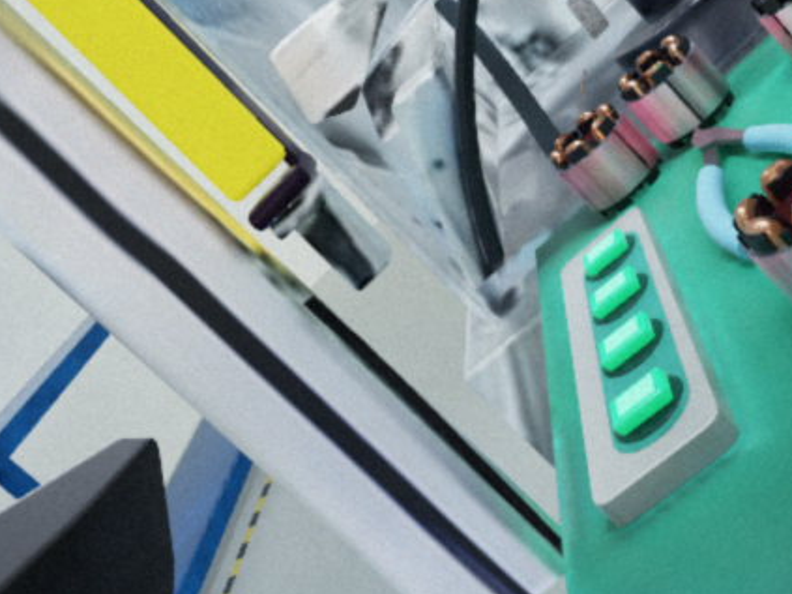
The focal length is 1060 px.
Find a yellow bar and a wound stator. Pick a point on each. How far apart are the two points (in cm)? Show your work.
Yellow bar: pixel (120, 17), depth ≈ 37.8 cm
Wound stator: pixel (660, 100), depth ≈ 42.9 cm
Offset across the image ≈ 20.5 cm
Depth offset = 42.9 - 37.8 = 5.1 cm
Distance = √(offset across the image² + depth offset²) = √(20.5² + 5.1²) = 21.1 cm
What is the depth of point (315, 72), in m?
0.45
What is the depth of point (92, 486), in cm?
6.6
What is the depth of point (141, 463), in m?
0.07
